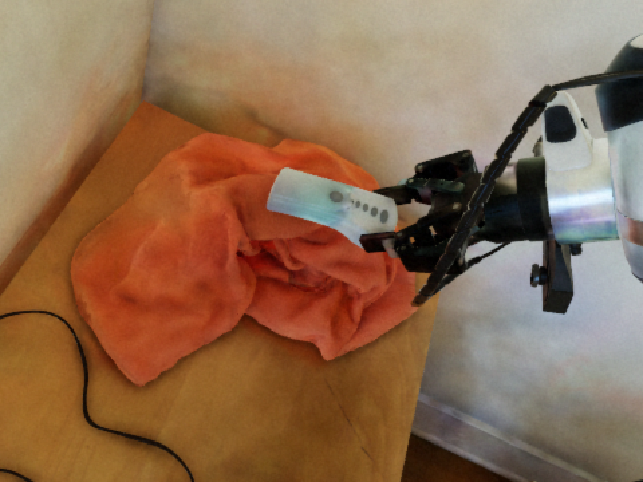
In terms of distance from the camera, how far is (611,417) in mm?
1235

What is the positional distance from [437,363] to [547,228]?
0.816 m

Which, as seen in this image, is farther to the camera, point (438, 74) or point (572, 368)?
point (572, 368)

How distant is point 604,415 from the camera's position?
123.9 cm

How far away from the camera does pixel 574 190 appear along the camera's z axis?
0.487 metres

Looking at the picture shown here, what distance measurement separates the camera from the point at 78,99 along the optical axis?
2.181 ft

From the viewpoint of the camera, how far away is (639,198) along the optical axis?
395mm

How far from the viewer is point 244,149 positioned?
2.401 ft

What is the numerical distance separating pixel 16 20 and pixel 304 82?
409 mm

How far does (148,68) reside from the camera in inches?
34.29

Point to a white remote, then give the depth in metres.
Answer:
(288, 196), 0.595 metres

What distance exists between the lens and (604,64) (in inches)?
26.19

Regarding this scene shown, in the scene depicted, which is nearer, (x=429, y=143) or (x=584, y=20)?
(x=584, y=20)

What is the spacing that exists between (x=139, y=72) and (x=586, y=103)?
1.954 ft

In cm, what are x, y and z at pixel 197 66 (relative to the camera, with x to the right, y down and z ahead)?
(-17.5, -24.7, 83.9)

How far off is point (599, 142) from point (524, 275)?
506 mm

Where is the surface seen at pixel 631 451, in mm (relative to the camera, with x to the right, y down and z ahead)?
(673, 459, 1323)

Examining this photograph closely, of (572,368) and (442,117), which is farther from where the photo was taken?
(572,368)
